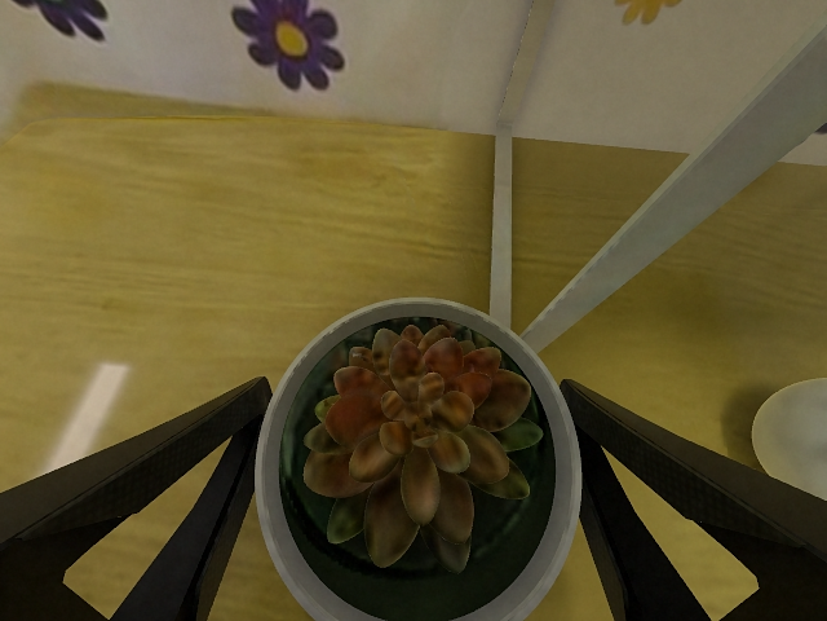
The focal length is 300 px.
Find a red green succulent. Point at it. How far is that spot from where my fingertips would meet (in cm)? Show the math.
Where the fingertips would meet: pixel (411, 396), depth ~ 9.9 cm
Red green succulent: pixel (446, 427), depth ~ 7.8 cm
Ahead = object depth - fingertip depth = 7.8 - 9.9 = -2.1 cm
Right of the fingertips ~ 0.9 cm
Down from the fingertips ~ 0.3 cm
Straight-line distance = sqrt(ahead**2 + right**2 + down**2) = sqrt((-2.1)**2 + 0.9**2 + 0.3**2) = 2.3 cm
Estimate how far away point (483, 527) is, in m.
0.088
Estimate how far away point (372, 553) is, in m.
0.069
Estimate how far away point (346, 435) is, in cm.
7.5
